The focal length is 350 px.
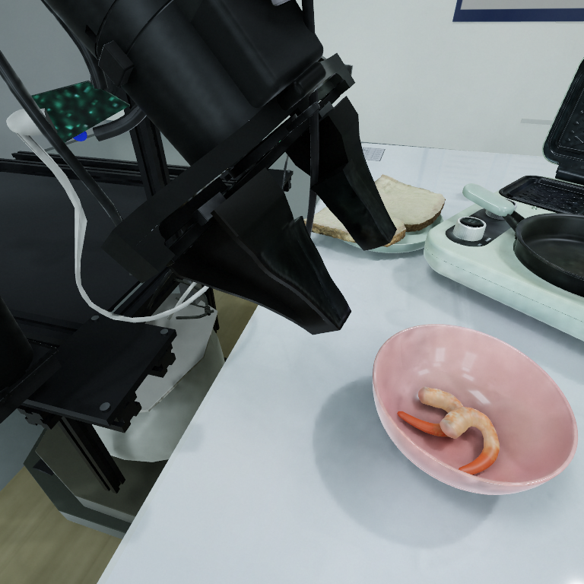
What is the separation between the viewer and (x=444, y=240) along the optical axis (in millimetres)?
415

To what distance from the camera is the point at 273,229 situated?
0.400ft

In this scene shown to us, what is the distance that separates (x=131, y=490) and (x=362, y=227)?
3.000 ft

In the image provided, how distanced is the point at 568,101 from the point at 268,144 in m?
0.649

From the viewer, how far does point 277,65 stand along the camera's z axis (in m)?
0.114

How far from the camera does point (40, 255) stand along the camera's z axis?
0.614m

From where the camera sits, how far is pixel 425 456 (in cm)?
20.9

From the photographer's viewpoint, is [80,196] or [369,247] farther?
[80,196]

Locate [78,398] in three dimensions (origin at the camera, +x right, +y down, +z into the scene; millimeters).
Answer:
(-206, 103, 339)

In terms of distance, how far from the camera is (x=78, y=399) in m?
0.338

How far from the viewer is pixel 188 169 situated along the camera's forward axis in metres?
0.114

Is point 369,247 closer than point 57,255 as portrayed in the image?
Yes

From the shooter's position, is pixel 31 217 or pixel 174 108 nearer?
pixel 174 108

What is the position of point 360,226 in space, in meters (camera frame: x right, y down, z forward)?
(0.037, -0.035, 0.189)

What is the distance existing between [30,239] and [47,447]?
1.907 feet

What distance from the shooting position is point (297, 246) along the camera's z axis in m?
0.135

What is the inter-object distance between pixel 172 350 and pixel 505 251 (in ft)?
2.189

